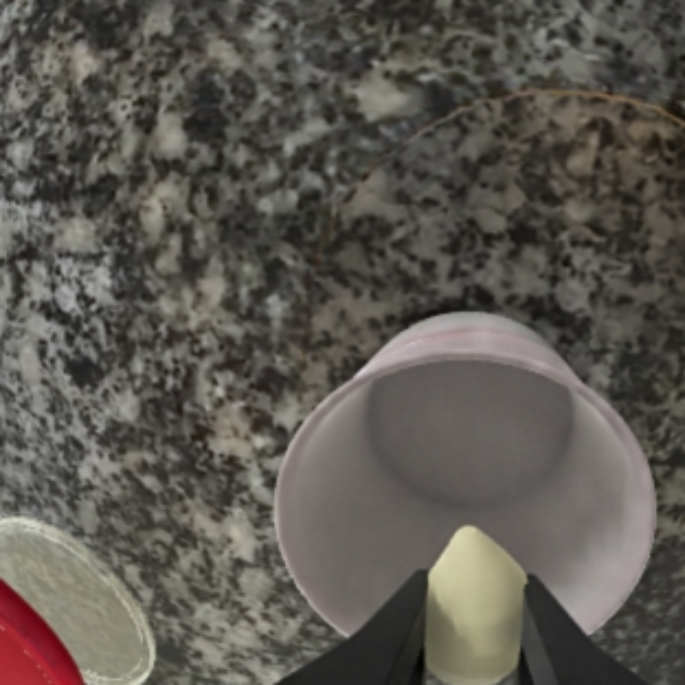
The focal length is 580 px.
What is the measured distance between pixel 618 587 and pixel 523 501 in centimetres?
8.1

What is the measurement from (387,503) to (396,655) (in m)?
0.15

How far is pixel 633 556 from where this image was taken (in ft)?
0.43

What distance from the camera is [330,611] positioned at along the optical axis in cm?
15.2

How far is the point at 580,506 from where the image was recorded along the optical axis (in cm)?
17.6

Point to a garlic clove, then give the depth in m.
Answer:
(486, 571), 0.090 m

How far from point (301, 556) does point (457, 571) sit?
0.233ft

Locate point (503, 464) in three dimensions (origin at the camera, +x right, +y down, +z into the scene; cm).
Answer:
(6.3, 4.8, 22.0)

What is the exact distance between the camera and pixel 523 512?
20.8 centimetres

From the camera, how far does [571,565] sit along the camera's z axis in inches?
6.35

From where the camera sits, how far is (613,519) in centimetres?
14.8

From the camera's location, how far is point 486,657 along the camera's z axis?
0.09m

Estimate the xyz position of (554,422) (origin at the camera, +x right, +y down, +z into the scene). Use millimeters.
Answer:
(80, 30, 210)

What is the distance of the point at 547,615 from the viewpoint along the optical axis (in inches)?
3.08
